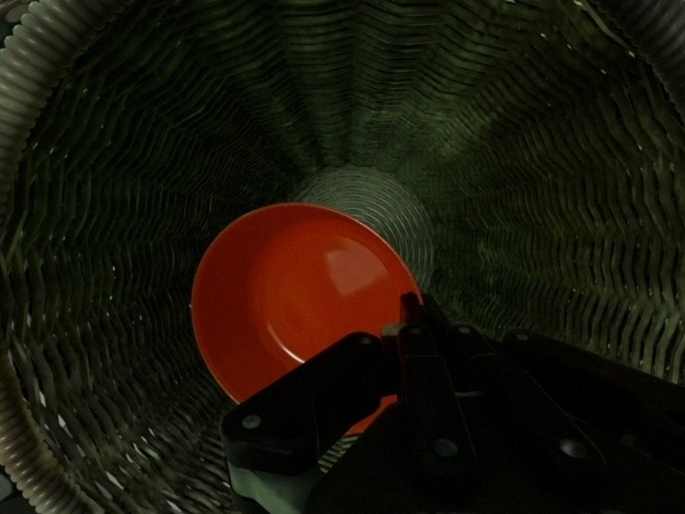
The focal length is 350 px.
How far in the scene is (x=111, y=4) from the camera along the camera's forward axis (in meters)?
0.103

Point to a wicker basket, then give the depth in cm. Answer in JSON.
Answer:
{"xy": [284, 60], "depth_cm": 16.8}

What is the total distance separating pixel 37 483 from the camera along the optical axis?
0.119 metres

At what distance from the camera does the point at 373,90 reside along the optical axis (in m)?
0.198

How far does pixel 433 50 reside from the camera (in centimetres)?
15.7

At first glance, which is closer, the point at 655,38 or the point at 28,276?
the point at 655,38

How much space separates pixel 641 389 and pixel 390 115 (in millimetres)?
197

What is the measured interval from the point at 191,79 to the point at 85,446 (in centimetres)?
15.4

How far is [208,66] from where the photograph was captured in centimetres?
15.0

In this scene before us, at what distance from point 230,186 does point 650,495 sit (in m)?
0.247

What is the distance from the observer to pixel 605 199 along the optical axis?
15.2 centimetres

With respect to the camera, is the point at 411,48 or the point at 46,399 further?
the point at 411,48

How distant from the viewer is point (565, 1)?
0.112 m

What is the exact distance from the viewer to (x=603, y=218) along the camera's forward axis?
15.9 centimetres

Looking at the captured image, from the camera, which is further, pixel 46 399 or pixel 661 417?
pixel 46 399

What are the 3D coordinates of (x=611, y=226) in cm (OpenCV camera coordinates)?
(12.3, -1.2, 15.4)

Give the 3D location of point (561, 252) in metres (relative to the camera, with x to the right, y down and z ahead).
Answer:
(0.121, -0.001, 0.186)

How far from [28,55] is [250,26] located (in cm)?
7.1
